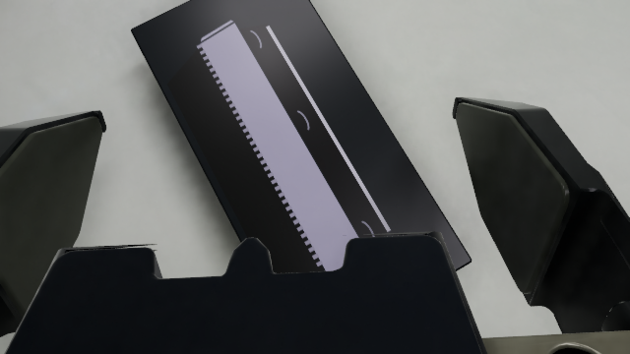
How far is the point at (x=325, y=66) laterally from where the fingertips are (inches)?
Right: 0.5 inches
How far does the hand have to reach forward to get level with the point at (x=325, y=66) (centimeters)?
Around 2.5 centimeters
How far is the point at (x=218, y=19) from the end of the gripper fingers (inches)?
Around 1.8 inches
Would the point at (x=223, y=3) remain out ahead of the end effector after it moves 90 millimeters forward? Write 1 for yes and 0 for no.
0
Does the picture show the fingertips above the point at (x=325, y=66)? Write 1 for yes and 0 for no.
0
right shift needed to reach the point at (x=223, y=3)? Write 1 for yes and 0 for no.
0
